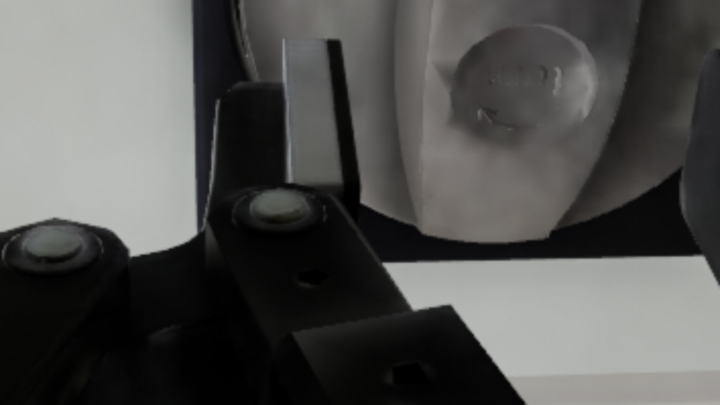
**Looking at this photo, is the spot at (529, 228) or the spot at (275, 259) farther from where the picture was taken?**
spot at (529, 228)

**The spot at (452, 90) vs the spot at (104, 381): is the first one nearer the camera? Write 1 for yes and 0 for no.**
0

**Judging from the image, how far is the spot at (104, 381) from the spot at (452, 90), in cm? Roughly is fine.**
8

**Estimate how far from the lens the spot at (395, 70) is. I need it in cm. Roughly is fine.**
20

**Give the 3D distance separating the spot at (395, 70) and the spot at (275, 259). I need it in cm. Roughly is fine.**
9

